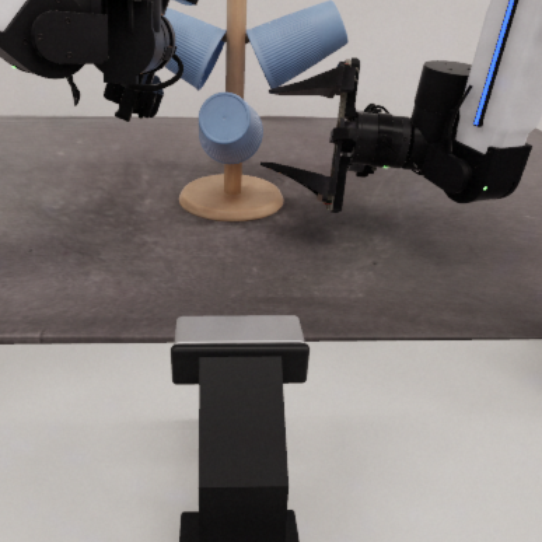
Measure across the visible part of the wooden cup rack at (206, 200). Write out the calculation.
Real span ≈ 14.0 cm
Edges: (180, 191), (280, 191)
Apparent span = 280 - 180 = 100 px
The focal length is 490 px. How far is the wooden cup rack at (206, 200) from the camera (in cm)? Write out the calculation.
Distance = focal length * real span / apparent span = 490 * 14.0 / 100 = 68.6 cm
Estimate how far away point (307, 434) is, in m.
0.34
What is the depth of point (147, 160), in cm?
85.0
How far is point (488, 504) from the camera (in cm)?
29.4
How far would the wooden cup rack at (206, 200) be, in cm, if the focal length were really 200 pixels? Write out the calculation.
Distance = focal length * real span / apparent span = 200 * 14.0 / 100 = 28.0 cm
